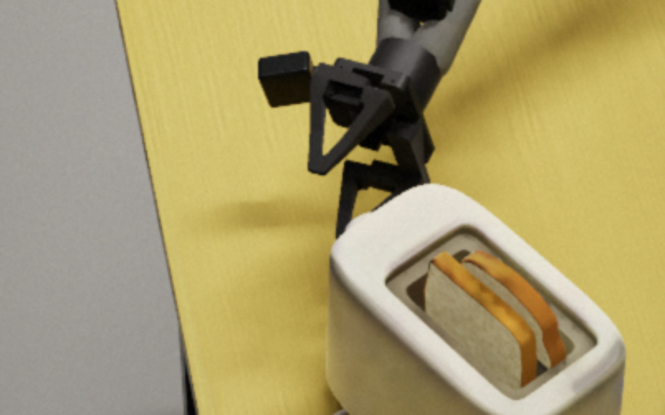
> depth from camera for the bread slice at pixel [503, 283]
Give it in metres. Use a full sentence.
The distance from the camera to the bread slice at pixel [503, 283] comes out to 2.17 m.
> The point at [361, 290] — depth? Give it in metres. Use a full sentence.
The estimated depth of the point at [361, 290] from the camera is 2.22 m.
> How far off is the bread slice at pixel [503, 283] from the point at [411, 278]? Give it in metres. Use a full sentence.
The estimated distance from the bread slice at pixel [503, 283] to the point at [411, 278] is 0.10 m.
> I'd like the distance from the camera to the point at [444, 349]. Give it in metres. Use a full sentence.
Seen from the camera, the point at [444, 349] lies at a depth of 2.19 m.
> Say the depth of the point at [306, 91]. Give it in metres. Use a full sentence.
The point at [306, 91] is at a depth of 2.39 m.
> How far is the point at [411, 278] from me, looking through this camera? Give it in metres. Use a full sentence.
The photo places the point at [411, 278] at a depth of 2.24 m.
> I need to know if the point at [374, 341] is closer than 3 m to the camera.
yes
